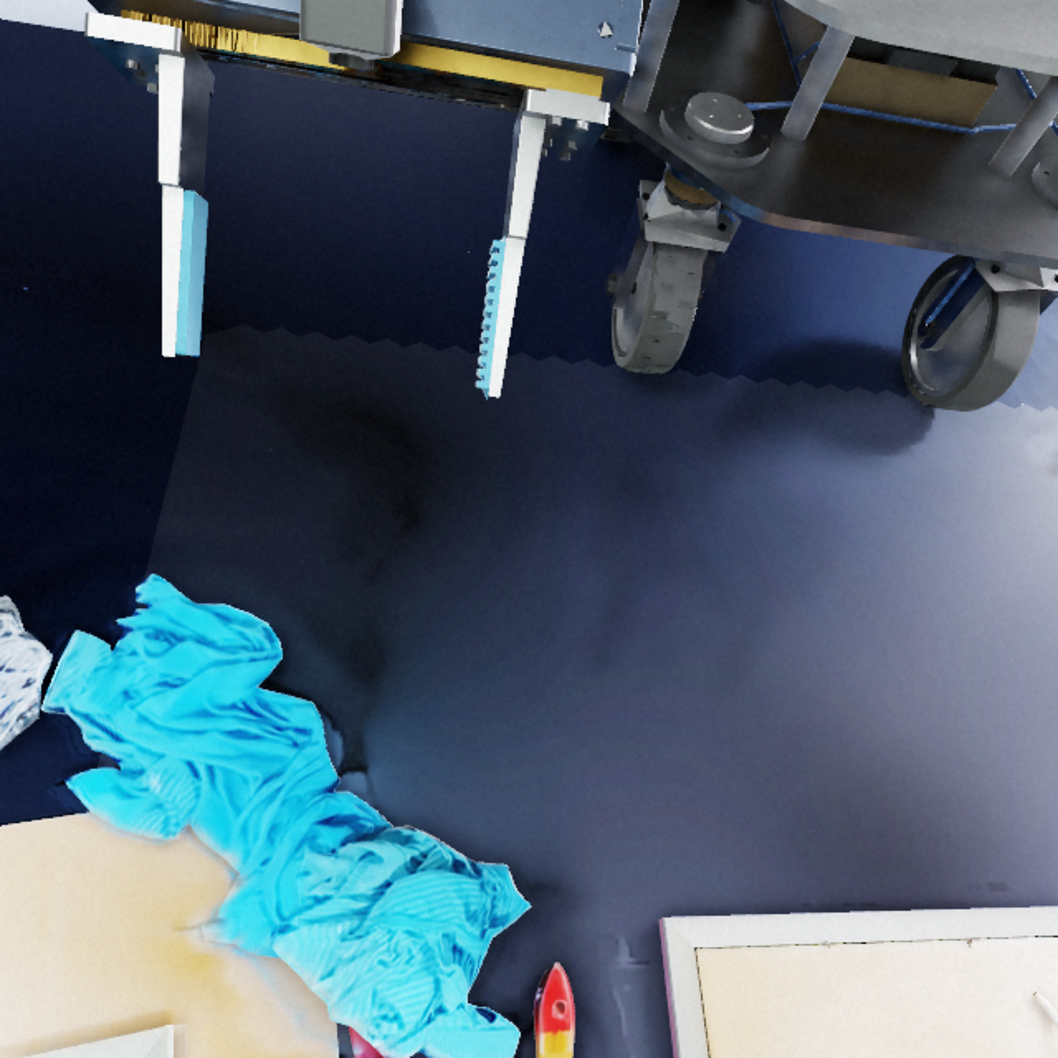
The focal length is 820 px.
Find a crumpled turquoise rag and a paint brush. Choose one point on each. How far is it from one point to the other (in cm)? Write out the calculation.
Crumpled turquoise rag: pixel (414, 931), depth ≈ 52.1 cm
Paint brush: pixel (559, 994), depth ≈ 54.0 cm
Difference in the image plane ≈ 10.6 cm
Depth difference = 54.0 - 52.1 = 1.9 cm
Distance = sqrt(difference in the image plane^2 + depth difference^2) = sqrt(10.6^2 + 1.9^2) = 10.8 cm
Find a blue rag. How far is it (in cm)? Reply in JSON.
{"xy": [190, 660], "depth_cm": 61.1}
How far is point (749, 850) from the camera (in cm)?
62.4
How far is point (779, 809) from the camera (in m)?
0.646
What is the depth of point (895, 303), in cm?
101.4
